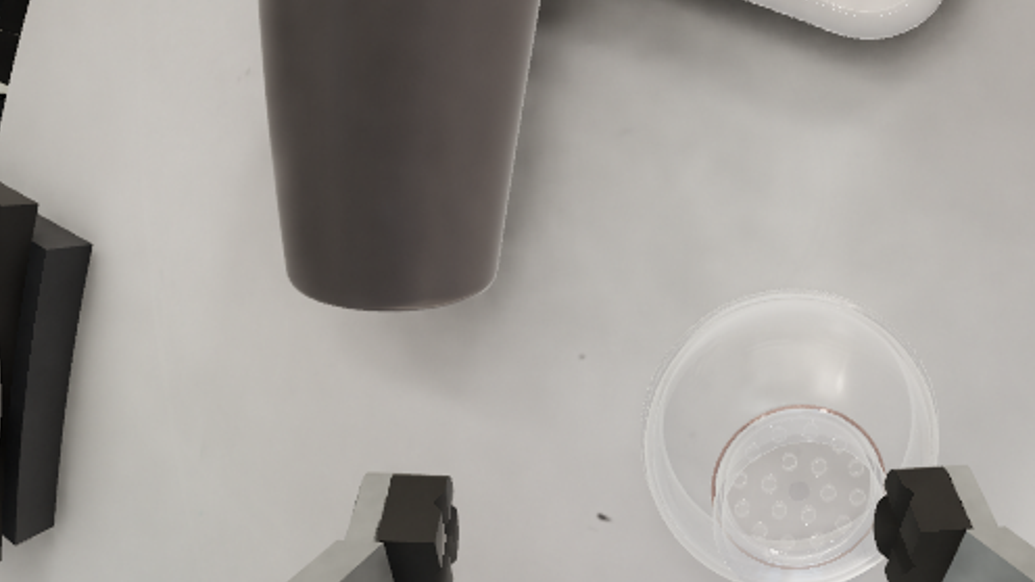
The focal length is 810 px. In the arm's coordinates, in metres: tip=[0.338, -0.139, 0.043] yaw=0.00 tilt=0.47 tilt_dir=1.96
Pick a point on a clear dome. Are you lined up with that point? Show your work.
Clear dome: pixel (700, 434)
Spot straight below the gripper: (695, 404)
Gap right in the image ≈ 0.002 m
Gap up in the image ≈ -0.006 m
Image right, in the arm's axes = (cos(yaw), sin(yaw)) = (cos(0.00), sin(0.00)) = (1.000, 0.000)
Image up, in the arm's axes = (-sin(yaw), cos(yaw)) = (0.000, 1.000)
Move = gap right * image right + gap up * image up = 0.002 * (1.000, 0.000) + (-0.006) * (0.000, 1.000) = (0.002, -0.006) m
New position = tip + move = (0.338, -0.139) + (0.002, -0.006) = (0.340, -0.145) m
Length of the move = sqrt(0.002^2 + (-0.006)^2) = 0.006 m
Lined up (within 0.02 m)? 0.006 < 0.02, so yes
